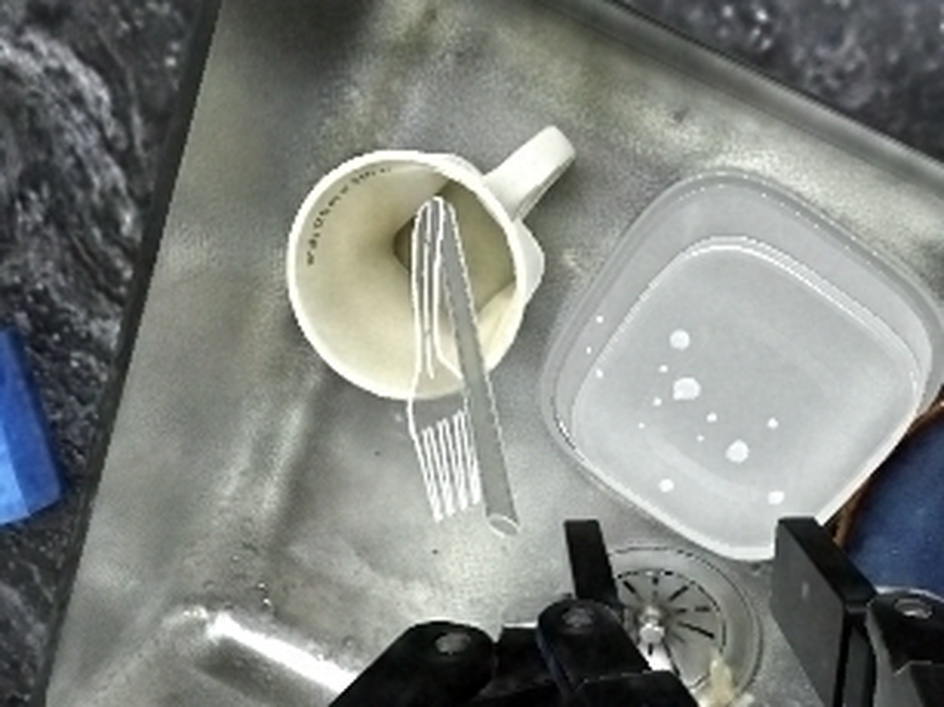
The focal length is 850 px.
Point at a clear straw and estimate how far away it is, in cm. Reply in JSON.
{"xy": [456, 281], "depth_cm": 35.3}
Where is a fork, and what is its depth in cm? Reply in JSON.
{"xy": [432, 404], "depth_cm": 32.4}
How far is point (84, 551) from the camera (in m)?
0.368
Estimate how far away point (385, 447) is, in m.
0.464
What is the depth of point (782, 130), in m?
0.363
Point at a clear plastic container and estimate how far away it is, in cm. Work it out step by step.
Pixel: (671, 367)
Opposite edges: (641, 510), (843, 228)
Size in the image = sqrt((843 - 641)^2 + (510 - 228)^2) = 347 px
Real size ≈ 15.7 cm
Depth = focal length * real size / size in the image = 850 * 15.7 / 347 = 38.5 cm
